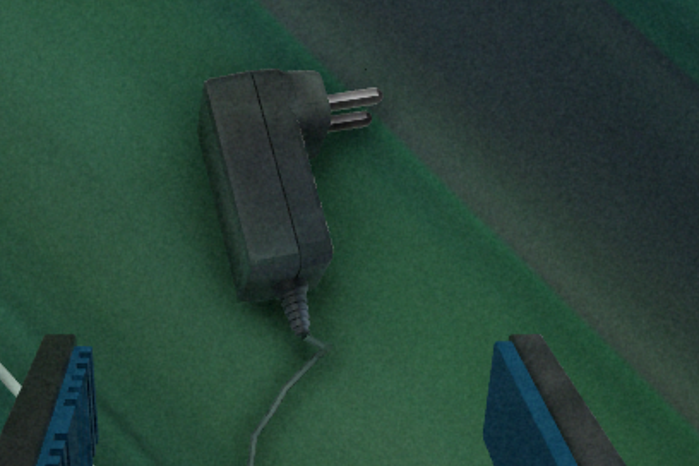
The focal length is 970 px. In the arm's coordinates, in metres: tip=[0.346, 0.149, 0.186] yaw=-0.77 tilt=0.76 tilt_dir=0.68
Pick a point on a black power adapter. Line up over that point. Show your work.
Black power adapter: pixel (235, 131)
Spot straight below the gripper: (232, 460)
Error right in the picture ≈ -0.004 m
Error up in the picture ≈ 0.088 m
Picture right, in the arm's axes = (cos(yaw), sin(yaw)) = (cos(-0.77), sin(-0.77)) = (0.718, -0.696)
Picture up, in the arm's axes = (-sin(yaw), cos(yaw)) = (0.696, 0.718)
Move = error right × picture right + error up × picture up = -0.004 × (0.718, -0.696) + 0.088 × (0.696, 0.718) = (0.058, 0.066) m
New position = tip + move = (0.346, 0.149) + (0.058, 0.066) = (0.404, 0.215) m
Distance to move = √(0.058² + 0.066²) = 0.088 m
Lined up before moving (within 0.02 m)? 0.088 ≥ 0.02, so no
